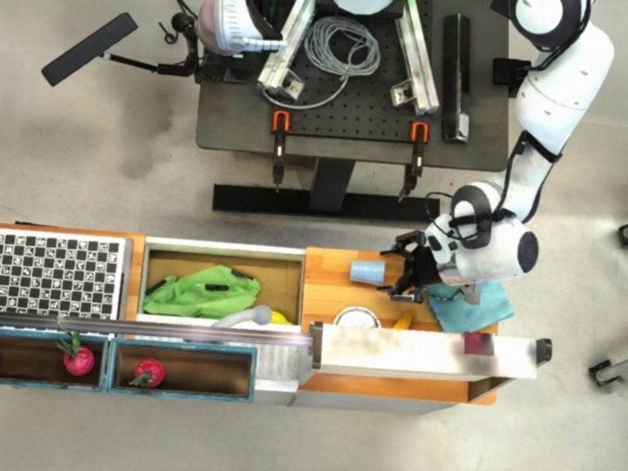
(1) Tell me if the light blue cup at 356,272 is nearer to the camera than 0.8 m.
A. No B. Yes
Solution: A
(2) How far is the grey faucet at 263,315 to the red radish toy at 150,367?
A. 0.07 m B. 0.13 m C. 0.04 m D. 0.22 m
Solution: D
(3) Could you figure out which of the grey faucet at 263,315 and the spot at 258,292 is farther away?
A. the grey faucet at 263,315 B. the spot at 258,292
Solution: B
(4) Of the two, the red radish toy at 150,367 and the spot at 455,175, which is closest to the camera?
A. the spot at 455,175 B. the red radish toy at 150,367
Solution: B
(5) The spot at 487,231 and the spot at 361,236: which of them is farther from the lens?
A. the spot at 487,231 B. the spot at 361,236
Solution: B
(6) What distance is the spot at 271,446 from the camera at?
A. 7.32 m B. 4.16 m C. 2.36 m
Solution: C
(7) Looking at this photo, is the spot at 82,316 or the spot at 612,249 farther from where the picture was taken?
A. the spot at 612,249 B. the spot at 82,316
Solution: A
